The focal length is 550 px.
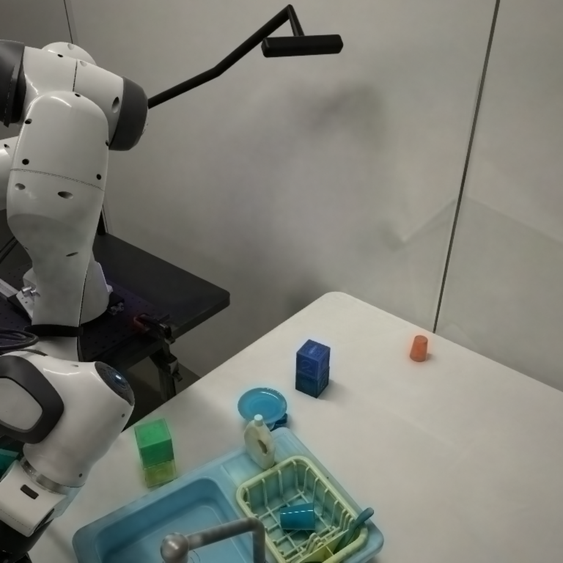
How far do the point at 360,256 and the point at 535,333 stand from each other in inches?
18.20

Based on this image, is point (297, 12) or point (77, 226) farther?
point (297, 12)

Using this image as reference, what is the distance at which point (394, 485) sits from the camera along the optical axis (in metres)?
0.999

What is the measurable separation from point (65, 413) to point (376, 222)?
922mm

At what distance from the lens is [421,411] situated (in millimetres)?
1155

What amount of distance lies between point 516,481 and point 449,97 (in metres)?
0.753

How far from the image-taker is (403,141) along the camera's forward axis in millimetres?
1222

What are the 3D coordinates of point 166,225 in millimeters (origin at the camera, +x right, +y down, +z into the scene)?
(-424, -206, 2016)

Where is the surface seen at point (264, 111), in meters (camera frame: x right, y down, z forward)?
(-0.046, -0.454, 1.463)

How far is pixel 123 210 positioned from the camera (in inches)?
85.84

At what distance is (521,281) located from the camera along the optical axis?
1.171 m

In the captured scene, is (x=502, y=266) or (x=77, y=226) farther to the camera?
(x=502, y=266)

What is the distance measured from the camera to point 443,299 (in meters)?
1.325

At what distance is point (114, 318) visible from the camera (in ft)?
3.988

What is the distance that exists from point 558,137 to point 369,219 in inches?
18.90

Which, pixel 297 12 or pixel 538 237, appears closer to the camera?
pixel 538 237

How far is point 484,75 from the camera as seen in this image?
1.048m

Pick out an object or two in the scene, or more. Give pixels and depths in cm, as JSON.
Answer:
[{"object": "green block", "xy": [154, 447], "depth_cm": 94.5}, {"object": "cream toy detergent bottle", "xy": [260, 448], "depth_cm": 88.7}, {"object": "blue block", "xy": [306, 363], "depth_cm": 114.9}, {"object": "grey toy faucet", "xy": [171, 547], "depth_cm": 58.6}, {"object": "blue toy utensil", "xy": [342, 542], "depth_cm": 80.8}, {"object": "light green dish rack", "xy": [361, 536], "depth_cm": 80.0}]
